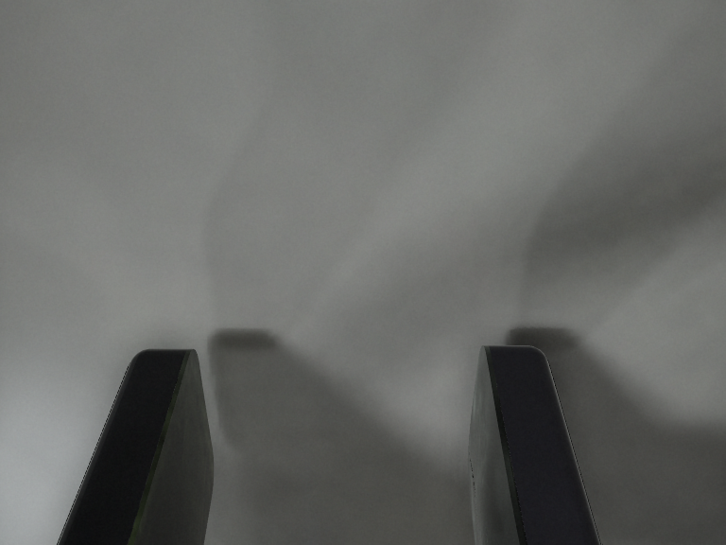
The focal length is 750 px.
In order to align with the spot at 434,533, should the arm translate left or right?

right

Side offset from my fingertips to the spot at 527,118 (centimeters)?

2.0 right

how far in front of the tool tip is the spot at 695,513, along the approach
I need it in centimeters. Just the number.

1.0

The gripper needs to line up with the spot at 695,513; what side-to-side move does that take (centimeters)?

5.4 right

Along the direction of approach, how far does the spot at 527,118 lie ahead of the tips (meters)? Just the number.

0.009

